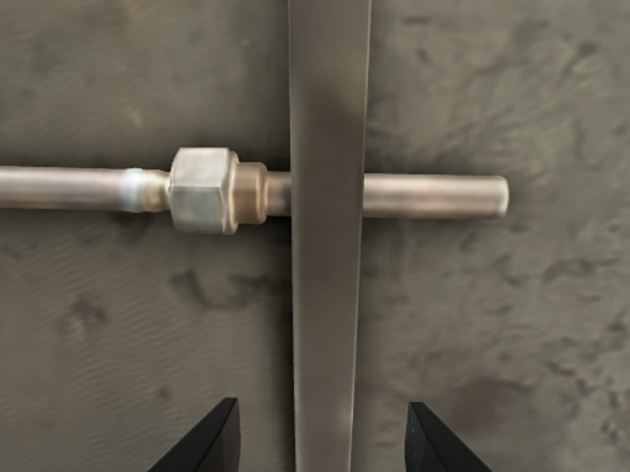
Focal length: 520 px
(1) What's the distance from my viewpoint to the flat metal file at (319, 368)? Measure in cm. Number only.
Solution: 16.8
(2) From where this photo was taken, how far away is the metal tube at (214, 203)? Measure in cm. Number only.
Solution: 14.4
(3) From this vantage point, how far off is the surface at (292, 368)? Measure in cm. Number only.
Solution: 18.6
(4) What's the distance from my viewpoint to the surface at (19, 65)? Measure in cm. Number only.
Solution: 16.2
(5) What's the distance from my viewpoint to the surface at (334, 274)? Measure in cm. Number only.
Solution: 15.5
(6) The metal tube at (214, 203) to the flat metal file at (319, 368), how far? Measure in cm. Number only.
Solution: 6.5
